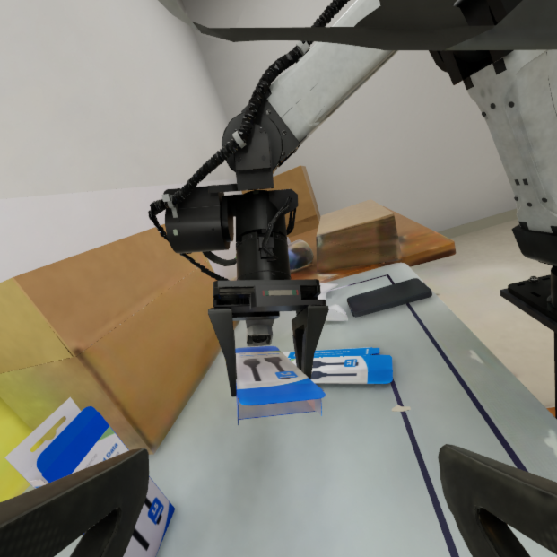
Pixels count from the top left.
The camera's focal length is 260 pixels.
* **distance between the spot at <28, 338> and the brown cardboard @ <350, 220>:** 79 centimetres
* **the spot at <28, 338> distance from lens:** 36 centimetres
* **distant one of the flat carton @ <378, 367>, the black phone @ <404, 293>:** the black phone
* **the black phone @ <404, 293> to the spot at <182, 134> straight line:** 149 centimetres
